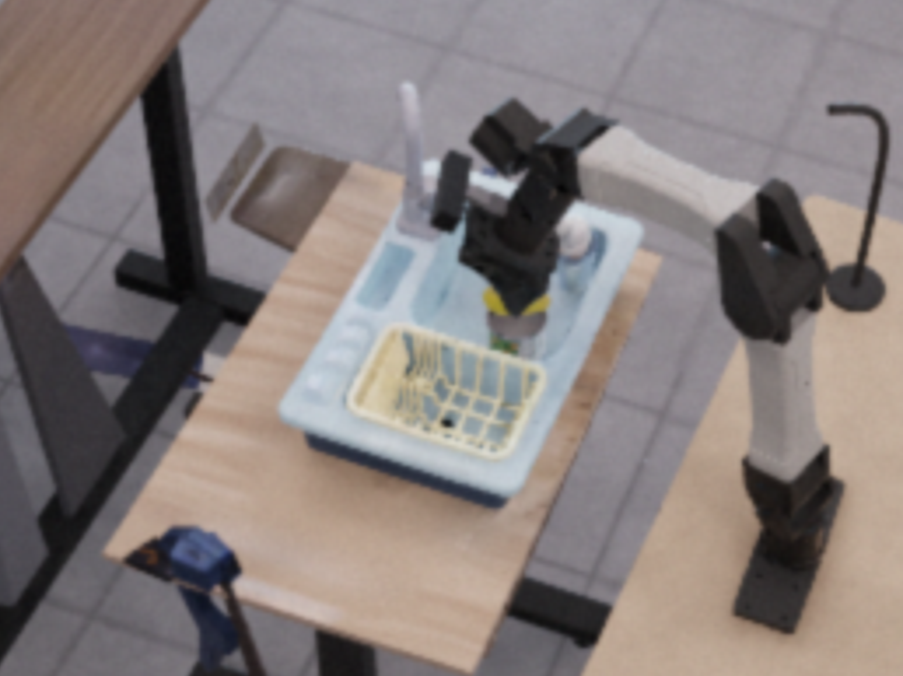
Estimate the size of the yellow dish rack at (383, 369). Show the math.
True span ~ 18.7 cm
Edge pixels: (364, 363), (528, 418)
Span in the image = sqrt((528 - 364)**2 + (418 - 363)**2) = 173 px
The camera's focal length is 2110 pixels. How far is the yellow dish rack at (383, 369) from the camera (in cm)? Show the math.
Depth = focal length * true span / span in the image = 2110 * 18.7 / 173 = 228.1 cm
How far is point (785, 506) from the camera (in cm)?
213.8
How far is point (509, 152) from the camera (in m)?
2.124
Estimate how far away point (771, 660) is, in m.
2.150
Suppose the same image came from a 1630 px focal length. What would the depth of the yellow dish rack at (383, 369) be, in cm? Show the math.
Depth = focal length * true span / span in the image = 1630 * 18.7 / 173 = 176.2 cm
